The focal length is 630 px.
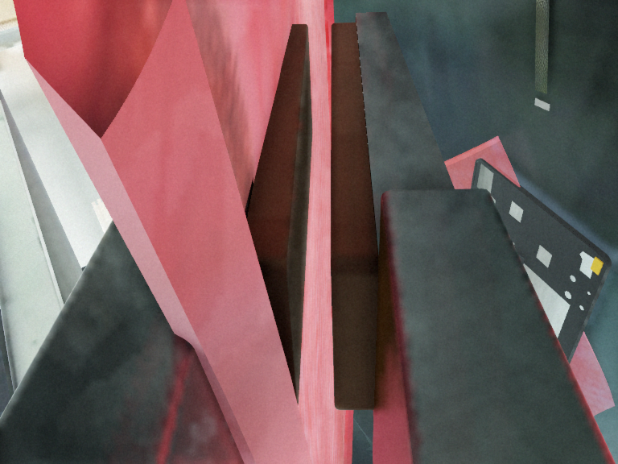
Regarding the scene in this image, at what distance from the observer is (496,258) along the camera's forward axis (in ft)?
0.100

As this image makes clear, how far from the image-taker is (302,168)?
6.0 cm

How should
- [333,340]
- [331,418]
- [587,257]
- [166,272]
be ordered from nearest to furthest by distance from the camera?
1. [166,272]
2. [333,340]
3. [331,418]
4. [587,257]

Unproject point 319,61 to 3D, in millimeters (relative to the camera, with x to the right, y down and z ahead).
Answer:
(3, -52, 192)

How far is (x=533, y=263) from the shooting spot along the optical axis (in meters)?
0.577

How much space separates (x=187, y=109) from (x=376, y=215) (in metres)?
0.025

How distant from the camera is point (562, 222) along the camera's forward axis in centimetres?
52.2

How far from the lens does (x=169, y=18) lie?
0.017 m

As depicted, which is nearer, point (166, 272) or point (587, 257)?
point (166, 272)

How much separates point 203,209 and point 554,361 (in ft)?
0.050

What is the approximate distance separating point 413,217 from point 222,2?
1.7 centimetres

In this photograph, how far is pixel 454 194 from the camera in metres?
0.035

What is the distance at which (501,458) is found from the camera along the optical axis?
22 mm

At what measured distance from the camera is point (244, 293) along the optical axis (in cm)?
2.7

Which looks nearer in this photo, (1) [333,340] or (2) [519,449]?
(2) [519,449]

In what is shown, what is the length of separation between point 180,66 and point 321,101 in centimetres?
19.0

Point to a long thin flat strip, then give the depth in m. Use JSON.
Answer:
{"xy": [541, 72], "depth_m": 0.493}

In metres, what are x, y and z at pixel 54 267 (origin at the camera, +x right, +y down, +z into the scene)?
(-0.354, 0.049, 0.873)
